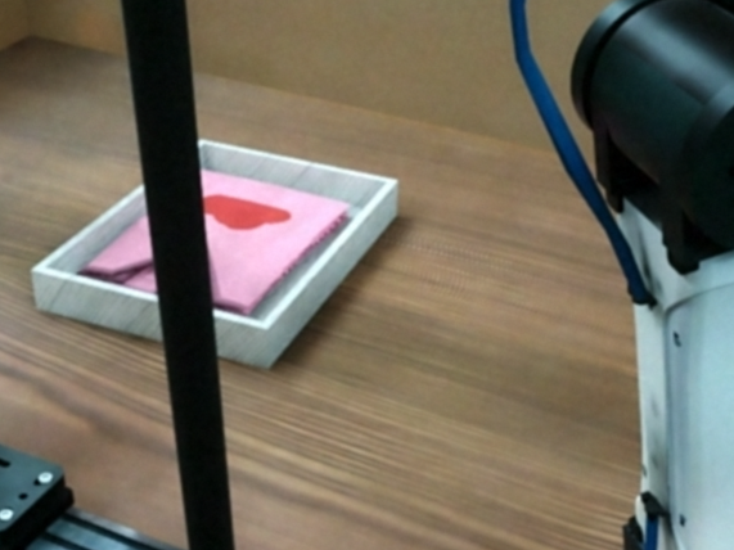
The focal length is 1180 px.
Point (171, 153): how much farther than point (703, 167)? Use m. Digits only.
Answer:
0.118
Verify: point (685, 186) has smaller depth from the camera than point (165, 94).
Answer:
yes
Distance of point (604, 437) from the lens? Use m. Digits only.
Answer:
0.892
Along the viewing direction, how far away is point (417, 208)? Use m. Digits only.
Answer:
1.207
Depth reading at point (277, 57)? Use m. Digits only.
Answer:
1.445
